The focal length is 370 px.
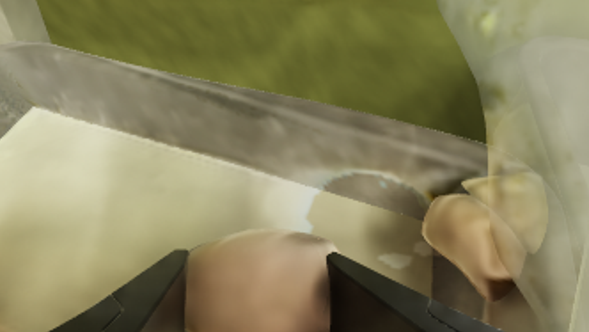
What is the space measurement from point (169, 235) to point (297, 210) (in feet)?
0.187

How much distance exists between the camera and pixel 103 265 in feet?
0.436

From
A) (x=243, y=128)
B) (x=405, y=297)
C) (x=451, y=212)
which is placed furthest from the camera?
(x=243, y=128)

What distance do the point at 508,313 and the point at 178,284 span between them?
0.350 feet

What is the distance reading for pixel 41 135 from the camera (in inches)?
6.36

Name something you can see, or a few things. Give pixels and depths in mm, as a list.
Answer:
- dumpling (252, 315): 85 mm

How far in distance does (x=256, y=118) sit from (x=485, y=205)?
8.8cm

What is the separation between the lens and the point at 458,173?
6.37 inches

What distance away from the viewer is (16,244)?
0.421 ft

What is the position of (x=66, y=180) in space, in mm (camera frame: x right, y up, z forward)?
(-106, -6, 151)

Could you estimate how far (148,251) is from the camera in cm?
14.1

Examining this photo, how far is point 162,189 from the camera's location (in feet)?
0.524

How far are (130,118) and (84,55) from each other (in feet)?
0.116

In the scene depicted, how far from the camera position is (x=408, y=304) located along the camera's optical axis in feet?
0.247

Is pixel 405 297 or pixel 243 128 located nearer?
pixel 405 297

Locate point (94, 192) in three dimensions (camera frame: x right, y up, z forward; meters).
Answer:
(-0.091, -0.012, 0.151)

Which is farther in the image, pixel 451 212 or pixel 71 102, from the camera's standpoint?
pixel 71 102

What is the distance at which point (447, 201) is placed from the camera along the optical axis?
14.7 centimetres
